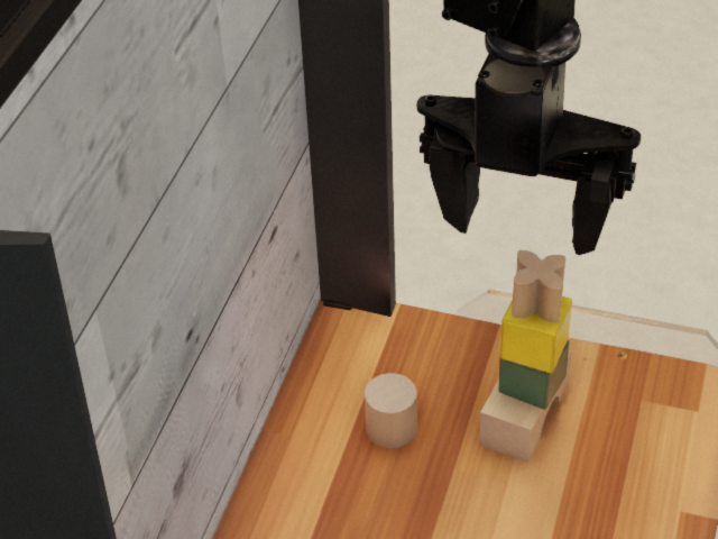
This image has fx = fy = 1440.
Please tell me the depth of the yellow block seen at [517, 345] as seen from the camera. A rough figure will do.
73 cm
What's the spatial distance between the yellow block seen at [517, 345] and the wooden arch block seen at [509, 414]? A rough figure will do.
5 cm
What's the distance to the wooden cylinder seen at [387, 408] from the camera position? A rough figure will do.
76 cm
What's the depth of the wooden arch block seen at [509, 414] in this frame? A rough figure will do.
75 cm
